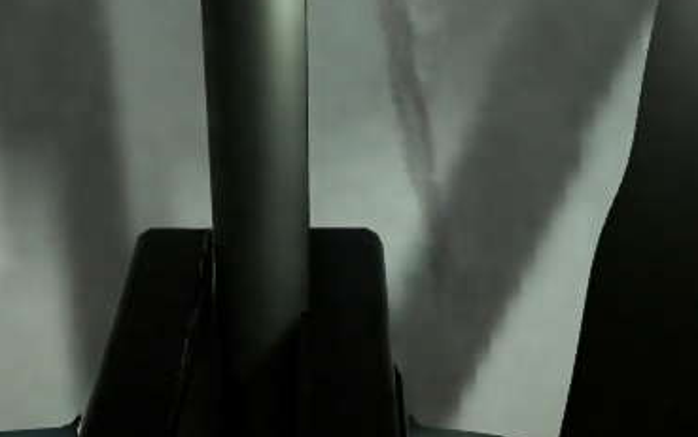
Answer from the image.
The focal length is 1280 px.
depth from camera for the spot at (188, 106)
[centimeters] 15.7cm
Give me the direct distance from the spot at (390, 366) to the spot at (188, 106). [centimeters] 7.1cm
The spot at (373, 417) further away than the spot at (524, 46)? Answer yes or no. No
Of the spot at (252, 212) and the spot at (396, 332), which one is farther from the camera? The spot at (396, 332)
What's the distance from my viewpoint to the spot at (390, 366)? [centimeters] 9.5cm
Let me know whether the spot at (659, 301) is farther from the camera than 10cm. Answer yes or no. Yes
